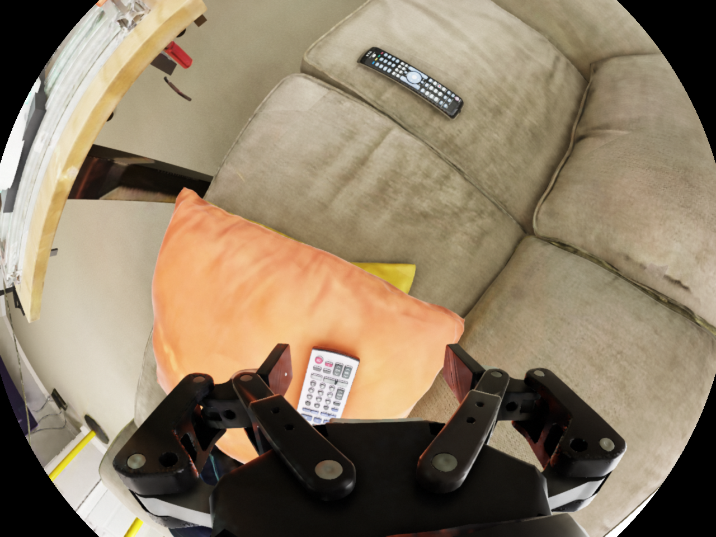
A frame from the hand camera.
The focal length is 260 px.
Q1. The point at (606, 127) is how far from the camera? A rough figure will do.
A1. 26 centimetres

Q2. Between the black remote located at (447, 98) and the point at (295, 321), which is further from where the shot was taken?
A2. The black remote located at (447, 98)

Q3. For the point at (462, 213) and the point at (267, 296), whose distance to the camera is larger?
A3. The point at (462, 213)

Q4. Determine the distance from the black remote located at (447, 98) to the point at (267, 296). A rough figure will do.
A4. 43 centimetres

